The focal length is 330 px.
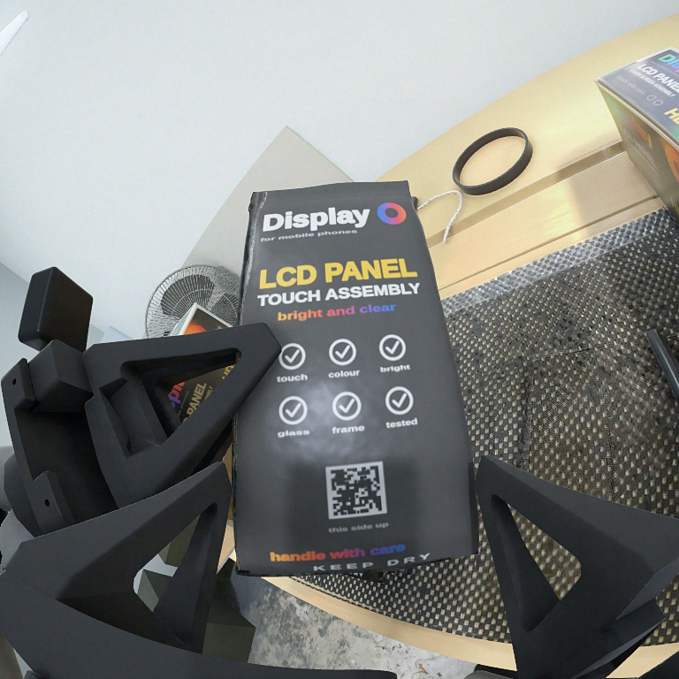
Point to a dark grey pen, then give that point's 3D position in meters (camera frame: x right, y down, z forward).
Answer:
[657, 343], at (0.212, 0.003, 0.151)

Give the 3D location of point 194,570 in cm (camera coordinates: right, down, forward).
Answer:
(-4.4, 7.0, 7.8)

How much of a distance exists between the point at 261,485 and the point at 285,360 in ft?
0.163

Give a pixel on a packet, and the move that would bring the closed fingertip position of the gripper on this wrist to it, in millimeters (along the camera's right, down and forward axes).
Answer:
(382, 443), offset (11, -9, 13)

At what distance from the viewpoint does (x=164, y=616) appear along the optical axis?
0.211 ft

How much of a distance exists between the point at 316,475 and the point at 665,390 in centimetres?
22.2

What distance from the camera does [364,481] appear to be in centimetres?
11.5

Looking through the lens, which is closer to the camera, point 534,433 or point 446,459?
point 446,459

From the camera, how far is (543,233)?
29.1 centimetres

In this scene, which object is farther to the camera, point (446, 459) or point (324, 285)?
point (324, 285)

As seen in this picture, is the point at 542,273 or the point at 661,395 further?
the point at 542,273

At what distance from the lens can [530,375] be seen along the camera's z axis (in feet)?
0.768

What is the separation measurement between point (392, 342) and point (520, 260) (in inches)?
9.69

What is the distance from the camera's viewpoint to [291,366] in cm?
13.0

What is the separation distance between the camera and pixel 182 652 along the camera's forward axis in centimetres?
2.6

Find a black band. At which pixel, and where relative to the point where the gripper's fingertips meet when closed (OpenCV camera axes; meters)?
[528,153], offset (0.245, -0.294, 0.239)

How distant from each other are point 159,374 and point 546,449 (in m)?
0.243

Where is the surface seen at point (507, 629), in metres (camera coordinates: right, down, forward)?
(0.109, 0.189, 0.139)

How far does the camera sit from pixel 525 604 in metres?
0.065

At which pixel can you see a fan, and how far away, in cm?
(201,290), 113.4 cm

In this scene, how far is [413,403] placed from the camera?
0.126 meters
